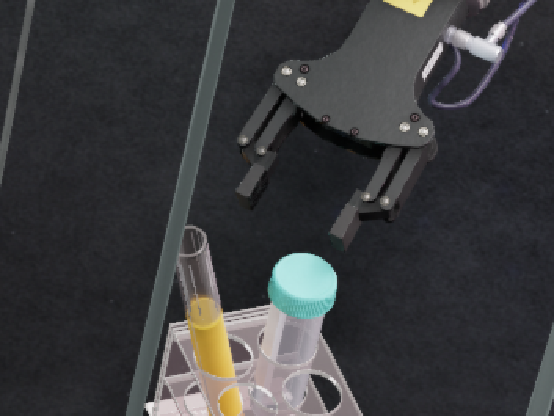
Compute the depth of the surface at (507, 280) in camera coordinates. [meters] 3.06
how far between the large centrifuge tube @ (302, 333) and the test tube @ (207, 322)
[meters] 0.06
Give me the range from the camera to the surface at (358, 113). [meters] 2.87
